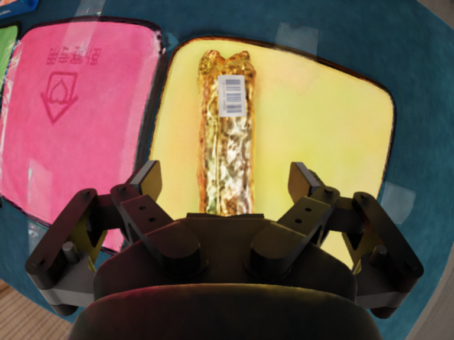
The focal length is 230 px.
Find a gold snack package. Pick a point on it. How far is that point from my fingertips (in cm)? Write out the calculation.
Where the fingertips would meet: at (225, 170), depth ≈ 15.5 cm
Gold snack package: at (223, 79), depth ≈ 19.9 cm
Ahead = object depth - fingertip depth = 19.9 - 15.5 = 4.4 cm
Right of the fingertips ≈ -0.2 cm
Down from the fingertips ≈ -8.3 cm
Distance = sqrt(ahead^2 + right^2 + down^2) = sqrt(4.4^2 + (-0.2)^2 + (-8.3)^2) = 9.4 cm
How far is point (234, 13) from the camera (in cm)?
23.7
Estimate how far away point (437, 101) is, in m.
0.247
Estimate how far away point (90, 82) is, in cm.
24.2
